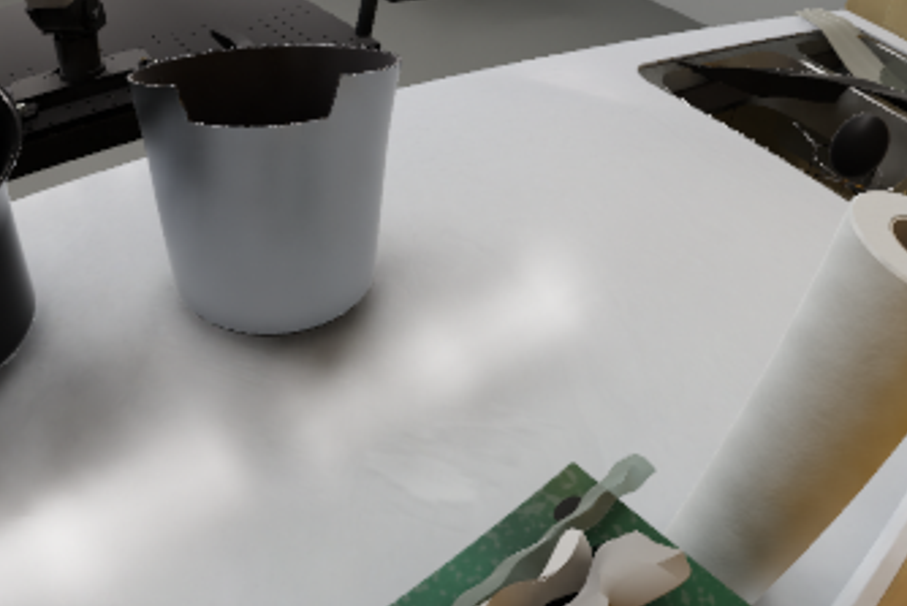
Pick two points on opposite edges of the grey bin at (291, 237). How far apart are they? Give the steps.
Actual size ≈ 13.8 cm
Opposite edges: (152, 190), (382, 190)
Apparent size = 382 - 152 = 230 px
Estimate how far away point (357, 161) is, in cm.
37.8
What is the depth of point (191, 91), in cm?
44.1
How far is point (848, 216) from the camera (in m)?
0.201
